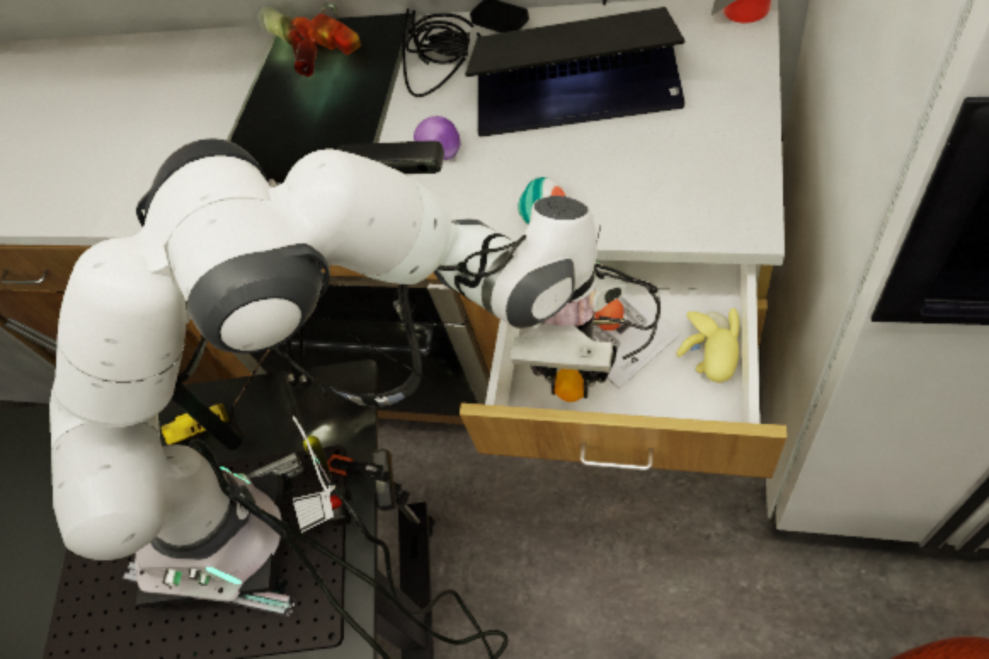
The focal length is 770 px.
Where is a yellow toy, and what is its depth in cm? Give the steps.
Location: (724, 351)
Edges: (707, 313), (707, 375)
Size in the image = 375 − 313 = 62 px
Physical size ≈ 10.3 cm
Distance from the camera = focal length × physical size / size in the image = 770 × 10.3 / 62 = 127.9 cm
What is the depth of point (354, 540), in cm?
115.5
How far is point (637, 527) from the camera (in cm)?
183.6
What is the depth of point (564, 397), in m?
1.190
